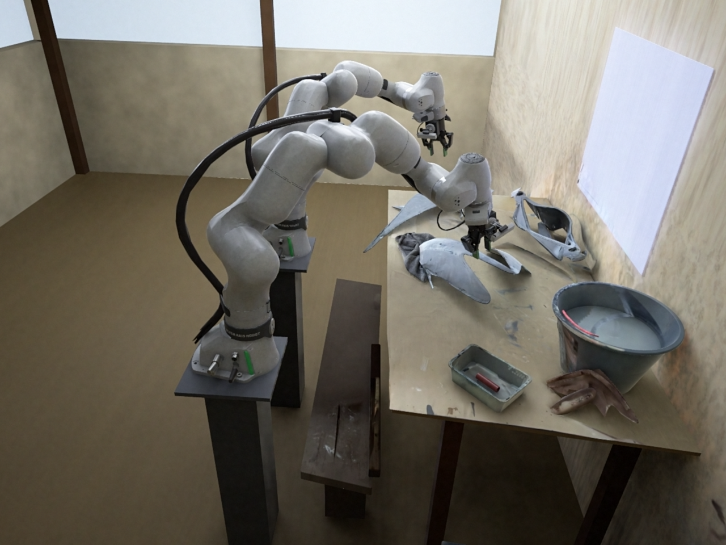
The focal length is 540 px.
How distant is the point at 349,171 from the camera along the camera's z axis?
3.904 ft

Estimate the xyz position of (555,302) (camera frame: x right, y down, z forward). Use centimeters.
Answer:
(48.7, 7.5, 135.9)

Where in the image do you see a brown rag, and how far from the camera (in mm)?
[588, 386], 1305 mm

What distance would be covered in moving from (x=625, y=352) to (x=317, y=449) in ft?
2.781

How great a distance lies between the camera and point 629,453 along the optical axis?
141.4 cm

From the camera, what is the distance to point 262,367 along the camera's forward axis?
136.7 centimetres

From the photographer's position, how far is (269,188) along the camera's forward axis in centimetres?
118.0

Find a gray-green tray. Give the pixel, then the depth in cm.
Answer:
[470,362], 143.8 cm

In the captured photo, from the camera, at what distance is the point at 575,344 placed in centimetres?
129.1

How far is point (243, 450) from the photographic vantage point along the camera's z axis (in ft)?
4.858

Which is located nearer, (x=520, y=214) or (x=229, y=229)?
(x=229, y=229)

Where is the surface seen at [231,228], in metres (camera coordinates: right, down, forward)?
(-0.299, -0.100, 1.221)

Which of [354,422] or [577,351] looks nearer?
[577,351]

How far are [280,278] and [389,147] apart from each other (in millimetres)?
792

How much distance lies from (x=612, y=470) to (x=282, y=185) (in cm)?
115.8

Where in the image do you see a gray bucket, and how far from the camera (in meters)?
[621,329], 1.374 meters

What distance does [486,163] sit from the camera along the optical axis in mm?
1472

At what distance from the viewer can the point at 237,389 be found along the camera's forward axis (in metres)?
1.324

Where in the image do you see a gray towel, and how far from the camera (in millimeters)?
(405, 244), 1985 millimeters

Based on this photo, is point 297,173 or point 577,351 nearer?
point 297,173

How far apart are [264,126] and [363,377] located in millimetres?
921
